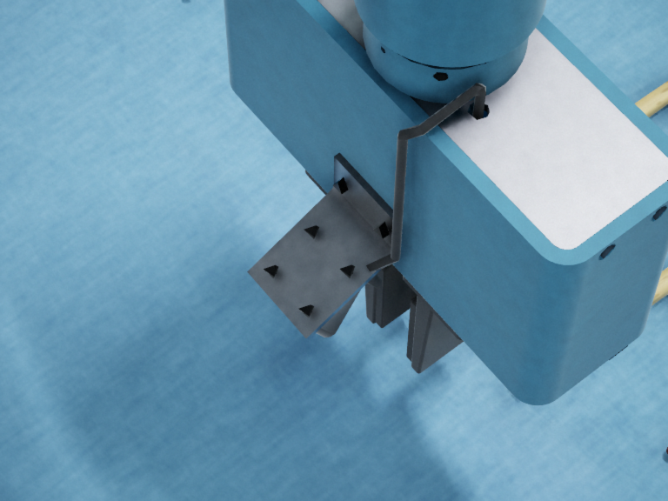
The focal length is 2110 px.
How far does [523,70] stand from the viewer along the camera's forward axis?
531 millimetres

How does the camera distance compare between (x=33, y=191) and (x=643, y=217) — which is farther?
(x=33, y=191)

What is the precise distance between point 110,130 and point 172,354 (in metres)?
0.091

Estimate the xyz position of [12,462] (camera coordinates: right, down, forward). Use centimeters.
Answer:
(-10.3, 6.8, 67.7)

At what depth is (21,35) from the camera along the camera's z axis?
758mm

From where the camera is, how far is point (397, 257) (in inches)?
22.66

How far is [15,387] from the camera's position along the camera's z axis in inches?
27.15

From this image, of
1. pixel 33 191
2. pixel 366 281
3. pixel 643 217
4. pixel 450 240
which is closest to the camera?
pixel 643 217

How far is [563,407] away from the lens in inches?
27.22

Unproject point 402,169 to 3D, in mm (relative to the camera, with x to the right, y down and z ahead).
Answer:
(17, -21, 534)

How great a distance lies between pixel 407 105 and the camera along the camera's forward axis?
52.6cm

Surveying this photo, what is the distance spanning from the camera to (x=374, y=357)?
2.292ft

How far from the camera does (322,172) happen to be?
601 mm

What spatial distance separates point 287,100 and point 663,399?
18.4 centimetres

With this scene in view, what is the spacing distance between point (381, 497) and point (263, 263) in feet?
0.375

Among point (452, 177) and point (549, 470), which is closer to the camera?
point (452, 177)

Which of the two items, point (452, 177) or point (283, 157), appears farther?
point (283, 157)

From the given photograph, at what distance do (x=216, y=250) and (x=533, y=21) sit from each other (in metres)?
0.234

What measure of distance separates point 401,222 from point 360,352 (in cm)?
14.7

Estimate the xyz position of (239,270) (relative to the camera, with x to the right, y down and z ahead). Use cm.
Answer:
(-3.2, 0.7, 71.3)

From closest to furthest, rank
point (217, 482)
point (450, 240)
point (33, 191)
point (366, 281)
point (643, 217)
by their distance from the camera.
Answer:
1. point (643, 217)
2. point (450, 240)
3. point (366, 281)
4. point (217, 482)
5. point (33, 191)

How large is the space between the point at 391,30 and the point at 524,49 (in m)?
0.043

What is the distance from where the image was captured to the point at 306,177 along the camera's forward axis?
73.2 cm
